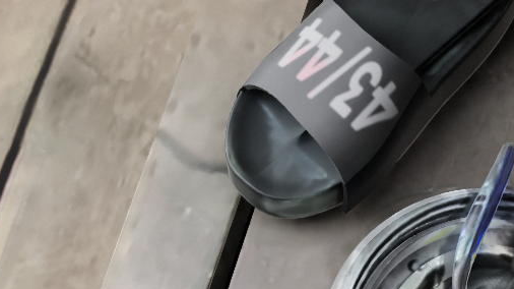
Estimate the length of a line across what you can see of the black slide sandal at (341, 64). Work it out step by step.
Actual size ≈ 9.5 cm
Edge pixels: (296, 26), (420, 132)
Size in pixels = √((420 - 296)² + (132 - 26)²) = 163 px
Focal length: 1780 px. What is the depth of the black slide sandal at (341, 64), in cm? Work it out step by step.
Distance = focal length × actual size / size in pixels = 1780 × 9.5 / 163 = 103.7 cm
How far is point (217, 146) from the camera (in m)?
1.07
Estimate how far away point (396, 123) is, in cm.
102.3
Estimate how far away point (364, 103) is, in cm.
101.2
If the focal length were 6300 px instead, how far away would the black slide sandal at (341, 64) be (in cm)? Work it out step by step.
Distance = focal length × actual size / size in pixels = 6300 × 9.5 / 163 = 367.2 cm
